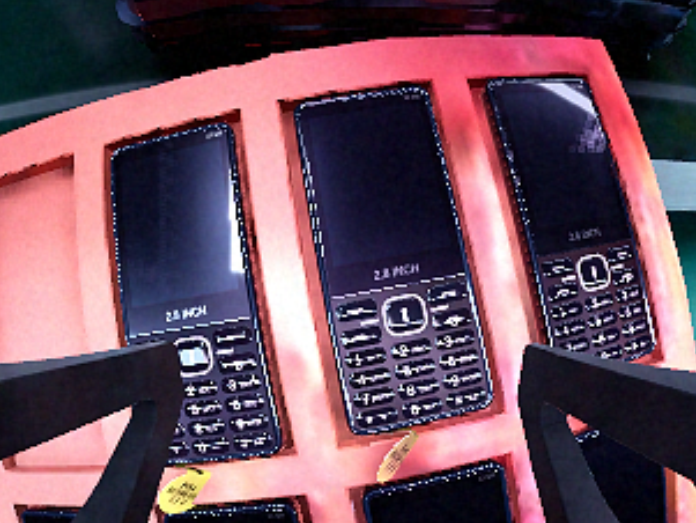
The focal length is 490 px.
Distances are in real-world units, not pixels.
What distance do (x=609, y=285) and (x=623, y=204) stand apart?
0.121 feet

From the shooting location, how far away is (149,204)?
0.177 metres

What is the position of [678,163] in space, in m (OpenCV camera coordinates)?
(0.252, -0.074, 0.306)

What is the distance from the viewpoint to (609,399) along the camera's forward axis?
0.194ft

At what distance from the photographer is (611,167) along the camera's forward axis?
0.186 meters

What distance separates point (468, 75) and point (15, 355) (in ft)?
0.766

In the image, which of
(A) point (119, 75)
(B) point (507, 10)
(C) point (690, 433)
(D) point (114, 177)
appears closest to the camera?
(C) point (690, 433)

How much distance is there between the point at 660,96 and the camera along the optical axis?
0.316 metres

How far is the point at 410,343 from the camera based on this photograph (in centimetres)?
16.9

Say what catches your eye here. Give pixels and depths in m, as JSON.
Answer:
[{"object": "phone", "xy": [216, 322], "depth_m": 0.170}]

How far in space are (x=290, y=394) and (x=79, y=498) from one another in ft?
0.342

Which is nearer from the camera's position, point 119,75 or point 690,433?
point 690,433

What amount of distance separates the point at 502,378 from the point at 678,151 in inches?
10.88

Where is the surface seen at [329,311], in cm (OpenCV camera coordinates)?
(-0.7, 1.7, 17.0)

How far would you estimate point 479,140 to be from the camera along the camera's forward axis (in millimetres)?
180

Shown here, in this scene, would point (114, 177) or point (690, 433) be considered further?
point (114, 177)

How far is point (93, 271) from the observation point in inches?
6.90

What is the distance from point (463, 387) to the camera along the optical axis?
6.60 inches
